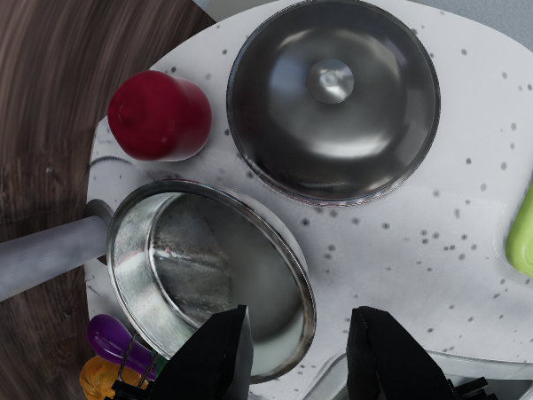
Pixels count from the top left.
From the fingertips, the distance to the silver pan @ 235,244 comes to 0.050 metres.
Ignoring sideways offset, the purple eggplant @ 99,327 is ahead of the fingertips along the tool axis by 0.026 metres.
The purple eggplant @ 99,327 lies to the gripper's left.
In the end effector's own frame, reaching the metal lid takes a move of 0.025 metres right, 0.080 metres up and 0.025 metres forward.
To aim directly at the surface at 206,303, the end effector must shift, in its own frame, down.
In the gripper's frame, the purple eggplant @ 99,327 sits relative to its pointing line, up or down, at 0.055 metres down.
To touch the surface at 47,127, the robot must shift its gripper 0.132 metres left, 0.074 metres up and 0.026 metres forward.
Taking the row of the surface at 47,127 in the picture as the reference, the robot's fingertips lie below it.
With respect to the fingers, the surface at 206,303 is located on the left.
